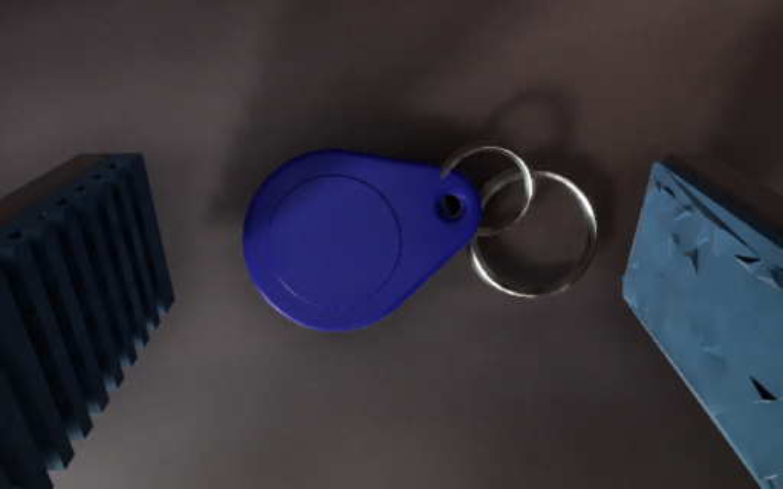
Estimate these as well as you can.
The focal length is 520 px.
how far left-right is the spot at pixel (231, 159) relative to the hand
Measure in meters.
0.028 m to the left.
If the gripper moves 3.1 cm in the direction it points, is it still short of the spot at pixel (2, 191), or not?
No.
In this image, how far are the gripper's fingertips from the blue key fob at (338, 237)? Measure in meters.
About 0.012 m.
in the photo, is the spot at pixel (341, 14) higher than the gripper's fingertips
Yes.
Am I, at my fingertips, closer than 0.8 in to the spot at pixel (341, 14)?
No.
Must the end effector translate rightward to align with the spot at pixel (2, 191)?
No.
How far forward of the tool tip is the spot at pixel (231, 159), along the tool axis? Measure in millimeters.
About 16 mm.
